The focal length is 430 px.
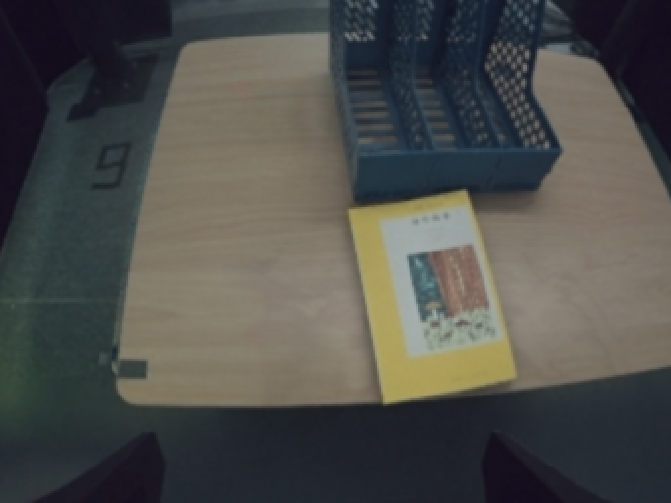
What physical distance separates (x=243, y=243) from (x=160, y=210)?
124 millimetres

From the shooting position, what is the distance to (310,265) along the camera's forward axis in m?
0.478

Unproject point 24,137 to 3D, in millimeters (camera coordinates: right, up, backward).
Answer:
(-1165, 463, -1283)

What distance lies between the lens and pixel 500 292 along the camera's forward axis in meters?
0.468

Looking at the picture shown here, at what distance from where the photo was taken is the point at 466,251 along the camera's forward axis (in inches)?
18.14

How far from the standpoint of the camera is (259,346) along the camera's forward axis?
435 mm

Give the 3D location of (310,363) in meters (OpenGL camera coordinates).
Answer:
(-0.025, -0.115, -0.428)

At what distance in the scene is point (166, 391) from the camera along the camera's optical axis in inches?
16.09

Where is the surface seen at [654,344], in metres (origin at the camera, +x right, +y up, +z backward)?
(0.418, -0.110, -0.441)

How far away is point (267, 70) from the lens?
0.629m

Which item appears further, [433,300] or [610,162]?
[610,162]

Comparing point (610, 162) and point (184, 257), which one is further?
point (610, 162)

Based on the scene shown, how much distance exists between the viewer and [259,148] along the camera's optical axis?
1.816 ft

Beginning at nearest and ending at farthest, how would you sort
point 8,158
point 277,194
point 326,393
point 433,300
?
point 326,393, point 433,300, point 277,194, point 8,158

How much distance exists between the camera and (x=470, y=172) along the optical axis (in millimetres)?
482

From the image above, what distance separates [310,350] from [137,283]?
0.722 feet

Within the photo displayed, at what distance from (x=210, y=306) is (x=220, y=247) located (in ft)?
0.240

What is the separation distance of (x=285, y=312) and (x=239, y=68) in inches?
16.35

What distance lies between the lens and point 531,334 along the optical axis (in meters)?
0.446

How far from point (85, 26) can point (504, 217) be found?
160.9cm

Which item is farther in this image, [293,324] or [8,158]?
[8,158]

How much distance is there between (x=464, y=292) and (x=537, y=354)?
4.49 inches

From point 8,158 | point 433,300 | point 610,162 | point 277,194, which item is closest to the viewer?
point 433,300
